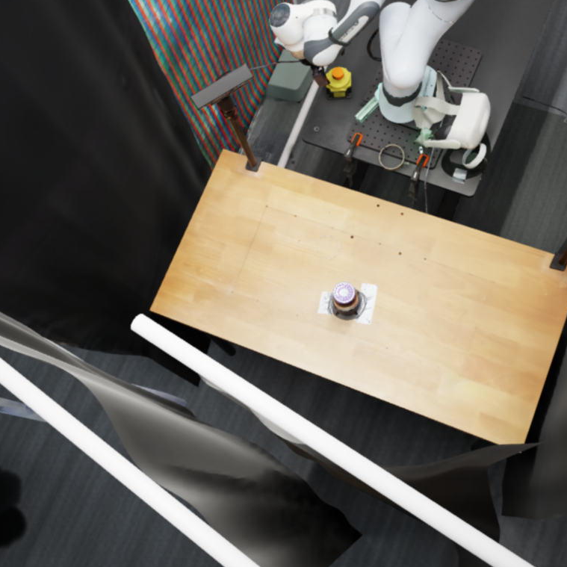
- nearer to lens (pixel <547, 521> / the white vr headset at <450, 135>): the white vr headset at <450, 135>
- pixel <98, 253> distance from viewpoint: 6.8 ft
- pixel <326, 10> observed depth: 6.5 ft
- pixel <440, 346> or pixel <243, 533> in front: pixel <243, 533>
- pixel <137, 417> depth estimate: 3.7 ft
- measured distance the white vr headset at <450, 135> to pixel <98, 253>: 3.5 ft
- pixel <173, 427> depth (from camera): 4.4 ft
